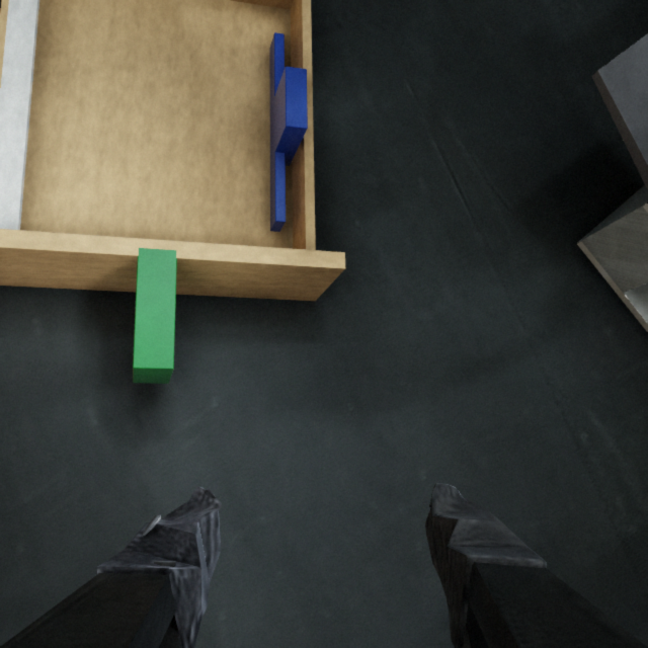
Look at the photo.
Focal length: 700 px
Quick check: how far is the spot at (242, 149) from the spot at (399, 269), in cm? Tell me briefly.
7.8 cm or so.
Please estimate how far the spot at (104, 469) lies from the spot at (639, 43). (Unit: cm) Tell me briefly.
Roughly 24.6 cm.
what is distance of the spot at (87, 413) to the camera
(Unit: cm) Tell me briefly.
Depth: 24.2 cm.
I want the one farther from the camera, the spot at (5, 103) or the spot at (399, 269). Tell me briefly.
I'd go with the spot at (399, 269).
